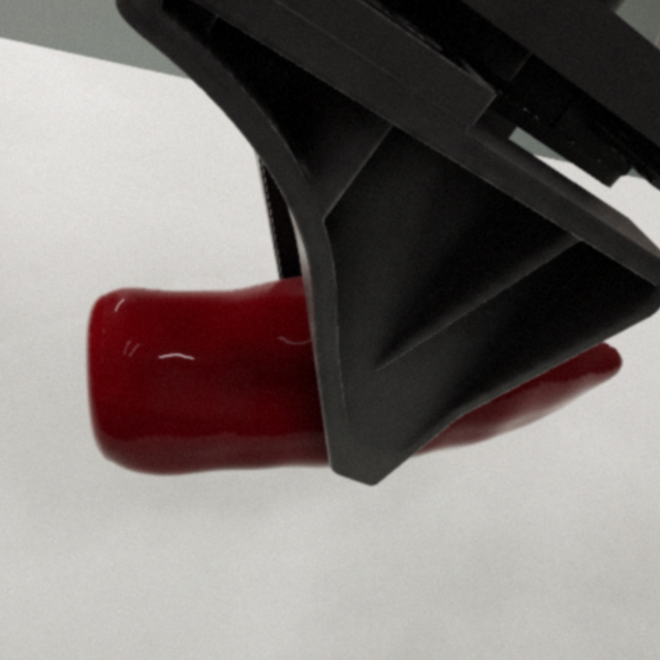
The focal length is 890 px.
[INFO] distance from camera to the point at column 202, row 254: 35.0 cm
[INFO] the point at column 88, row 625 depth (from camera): 21.2 cm
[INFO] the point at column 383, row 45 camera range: 11.3 cm
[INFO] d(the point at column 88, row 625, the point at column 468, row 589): 9.7 cm
